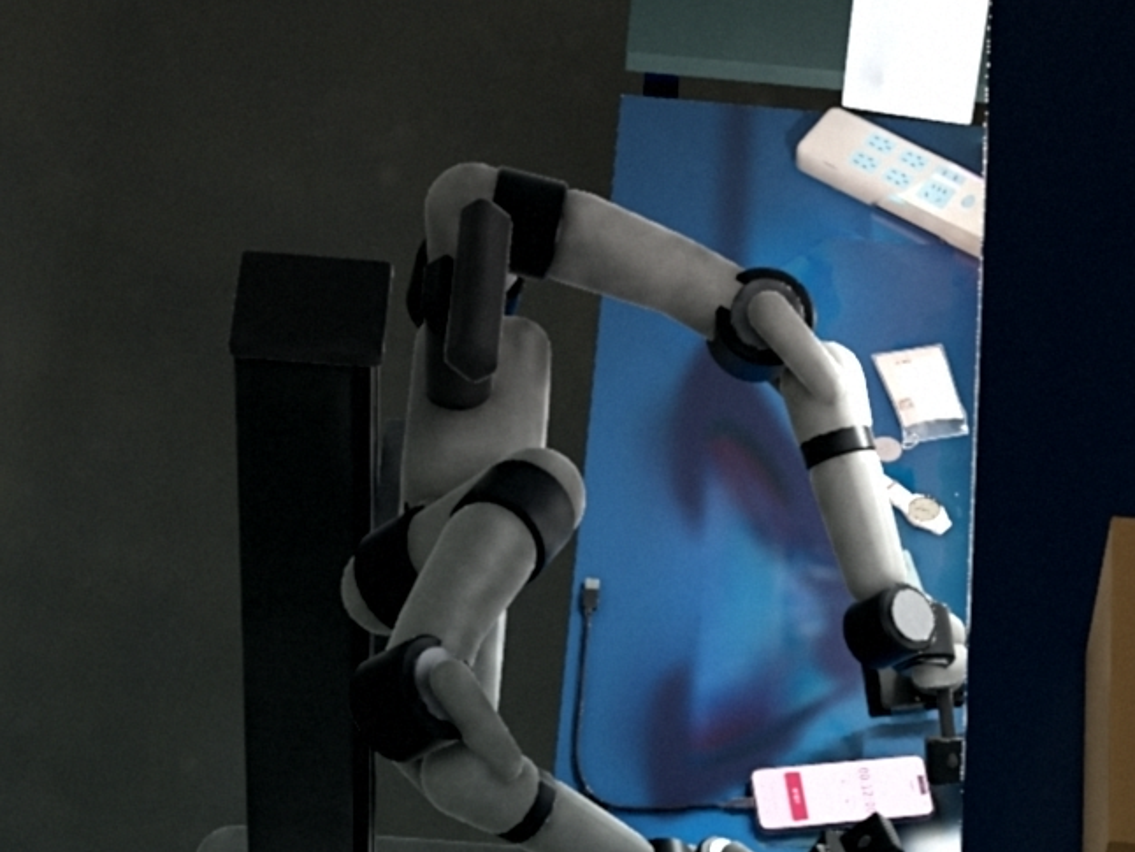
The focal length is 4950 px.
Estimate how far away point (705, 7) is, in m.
5.059
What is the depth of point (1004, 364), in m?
3.932
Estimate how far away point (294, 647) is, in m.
4.407
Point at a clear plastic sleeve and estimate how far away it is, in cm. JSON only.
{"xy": [932, 406], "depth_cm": 473.5}
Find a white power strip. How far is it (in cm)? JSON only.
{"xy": [933, 211], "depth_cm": 487.1}
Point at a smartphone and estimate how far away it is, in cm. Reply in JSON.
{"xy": [831, 789], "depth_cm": 445.7}
